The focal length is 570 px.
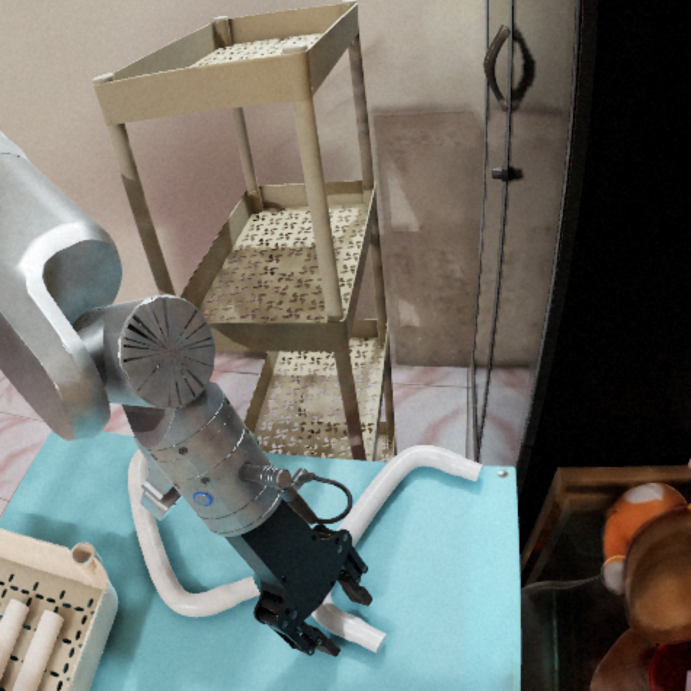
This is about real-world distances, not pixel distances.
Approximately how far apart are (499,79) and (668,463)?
646mm

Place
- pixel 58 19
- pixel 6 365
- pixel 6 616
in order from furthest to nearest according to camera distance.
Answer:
pixel 58 19 > pixel 6 616 > pixel 6 365

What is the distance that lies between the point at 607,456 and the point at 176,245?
125.3 cm

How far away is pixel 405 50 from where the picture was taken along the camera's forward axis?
1.086 m

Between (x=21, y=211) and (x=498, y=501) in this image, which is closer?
(x=21, y=211)

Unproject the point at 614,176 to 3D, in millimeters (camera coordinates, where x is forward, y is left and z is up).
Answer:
(423, -226, 137)

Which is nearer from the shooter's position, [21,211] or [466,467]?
[21,211]

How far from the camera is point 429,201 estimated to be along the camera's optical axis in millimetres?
1324

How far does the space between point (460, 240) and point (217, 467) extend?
1186 millimetres

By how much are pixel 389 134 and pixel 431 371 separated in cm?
72.9

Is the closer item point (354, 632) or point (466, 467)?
point (354, 632)

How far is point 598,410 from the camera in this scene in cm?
60.9

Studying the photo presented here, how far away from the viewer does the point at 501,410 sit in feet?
2.874

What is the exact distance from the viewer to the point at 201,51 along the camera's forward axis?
602mm

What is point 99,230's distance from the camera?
30.8 cm

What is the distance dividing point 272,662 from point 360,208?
59.1 cm

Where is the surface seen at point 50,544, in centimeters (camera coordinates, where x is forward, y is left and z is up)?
(43.5, 25.8, -18.1)

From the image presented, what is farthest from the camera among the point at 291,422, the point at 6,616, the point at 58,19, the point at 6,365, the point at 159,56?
the point at 58,19

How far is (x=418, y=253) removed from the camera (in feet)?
4.688

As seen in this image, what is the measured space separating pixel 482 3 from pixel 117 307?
1.061m

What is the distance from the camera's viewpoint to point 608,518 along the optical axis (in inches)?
24.28

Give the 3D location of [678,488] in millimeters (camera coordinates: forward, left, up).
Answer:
(604, -408, -185)

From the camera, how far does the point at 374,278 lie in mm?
860
